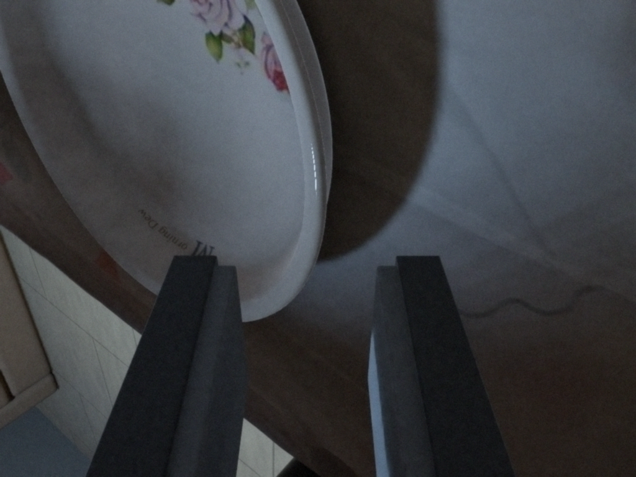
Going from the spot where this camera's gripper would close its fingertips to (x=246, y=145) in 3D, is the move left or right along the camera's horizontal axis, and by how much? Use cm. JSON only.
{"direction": "left", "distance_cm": 2.1}

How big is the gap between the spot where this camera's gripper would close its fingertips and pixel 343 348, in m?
0.117

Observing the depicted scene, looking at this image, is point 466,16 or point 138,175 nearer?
point 466,16

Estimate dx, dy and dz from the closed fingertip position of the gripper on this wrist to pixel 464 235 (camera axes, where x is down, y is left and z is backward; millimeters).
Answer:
(-15, -41, -55)

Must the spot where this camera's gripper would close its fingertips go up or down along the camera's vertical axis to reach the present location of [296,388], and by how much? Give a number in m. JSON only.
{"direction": "down", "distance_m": 0.051}

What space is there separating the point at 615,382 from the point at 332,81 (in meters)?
0.107

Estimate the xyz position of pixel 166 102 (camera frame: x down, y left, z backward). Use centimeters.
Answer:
(-4.8, 5.3, -19.6)

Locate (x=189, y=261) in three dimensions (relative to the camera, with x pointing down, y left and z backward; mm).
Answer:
(3, 19, -84)

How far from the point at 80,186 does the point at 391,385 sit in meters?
0.196

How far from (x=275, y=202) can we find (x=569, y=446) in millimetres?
114

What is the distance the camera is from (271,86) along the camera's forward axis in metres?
0.159

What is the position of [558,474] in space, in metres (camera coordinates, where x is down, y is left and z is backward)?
(0.071, -0.072, -0.167)

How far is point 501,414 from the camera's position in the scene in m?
0.170

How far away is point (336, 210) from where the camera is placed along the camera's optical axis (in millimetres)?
174

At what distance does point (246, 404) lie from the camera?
0.923 ft

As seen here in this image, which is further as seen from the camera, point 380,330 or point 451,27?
point 451,27

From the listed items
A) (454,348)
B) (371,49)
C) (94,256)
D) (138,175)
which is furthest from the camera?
(94,256)

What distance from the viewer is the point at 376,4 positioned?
133 mm

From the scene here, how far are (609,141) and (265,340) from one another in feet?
0.534

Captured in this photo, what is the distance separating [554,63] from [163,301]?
0.299 ft

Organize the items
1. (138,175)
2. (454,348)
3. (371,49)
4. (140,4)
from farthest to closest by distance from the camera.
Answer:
(138,175) > (140,4) > (371,49) > (454,348)

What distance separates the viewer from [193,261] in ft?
0.274

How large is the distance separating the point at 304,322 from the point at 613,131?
0.132 meters

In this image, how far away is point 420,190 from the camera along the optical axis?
151 millimetres

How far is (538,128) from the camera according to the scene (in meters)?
0.123

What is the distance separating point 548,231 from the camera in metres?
0.132

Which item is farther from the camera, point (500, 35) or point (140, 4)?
point (140, 4)
